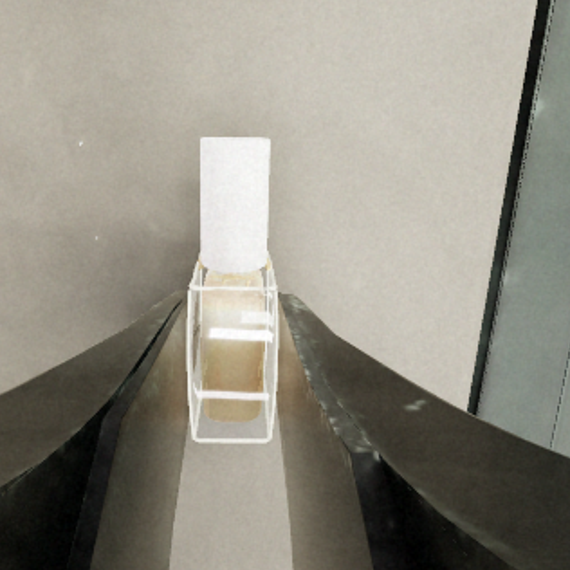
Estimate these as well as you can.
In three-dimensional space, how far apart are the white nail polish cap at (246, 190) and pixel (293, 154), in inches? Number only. 1.7
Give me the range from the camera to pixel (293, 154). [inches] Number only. 4.7
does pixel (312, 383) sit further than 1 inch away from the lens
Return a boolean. true
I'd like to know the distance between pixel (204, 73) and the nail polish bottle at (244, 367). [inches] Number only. 3.2
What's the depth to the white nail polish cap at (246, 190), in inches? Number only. 3.2
